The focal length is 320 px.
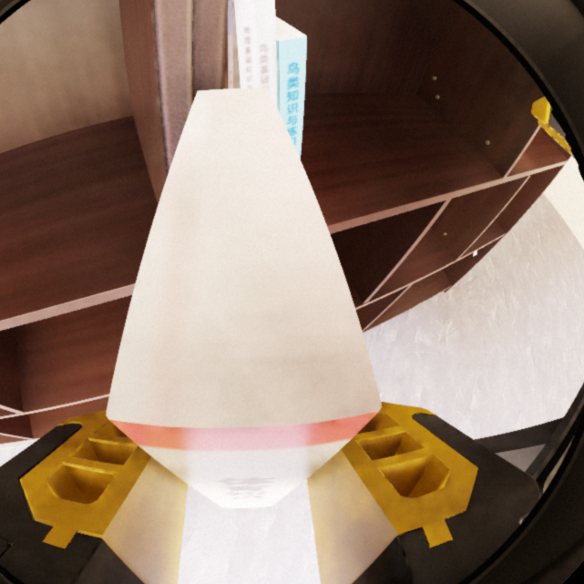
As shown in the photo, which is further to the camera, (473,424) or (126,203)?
(473,424)

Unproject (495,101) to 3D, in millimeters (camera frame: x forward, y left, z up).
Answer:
(460, -408, 334)

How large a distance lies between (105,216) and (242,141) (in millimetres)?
281

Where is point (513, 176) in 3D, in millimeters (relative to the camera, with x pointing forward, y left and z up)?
(544, -478, 217)

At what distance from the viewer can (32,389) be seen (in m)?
0.49

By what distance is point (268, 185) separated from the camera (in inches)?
2.50

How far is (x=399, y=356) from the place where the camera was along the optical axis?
127.0cm

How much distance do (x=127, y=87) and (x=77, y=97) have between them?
0.07m

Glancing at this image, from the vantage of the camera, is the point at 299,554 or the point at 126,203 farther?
the point at 299,554

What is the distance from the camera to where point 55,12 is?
0.19m

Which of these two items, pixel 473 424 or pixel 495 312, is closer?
pixel 473 424

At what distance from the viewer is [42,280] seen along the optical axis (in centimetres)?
24.1

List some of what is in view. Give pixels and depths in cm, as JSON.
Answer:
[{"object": "white book", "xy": [203, 401], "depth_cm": 3.3}]

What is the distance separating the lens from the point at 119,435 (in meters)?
0.07

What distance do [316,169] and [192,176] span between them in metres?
0.36

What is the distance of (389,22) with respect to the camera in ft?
1.36

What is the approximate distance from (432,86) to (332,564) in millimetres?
773

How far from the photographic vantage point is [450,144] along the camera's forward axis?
0.52 metres
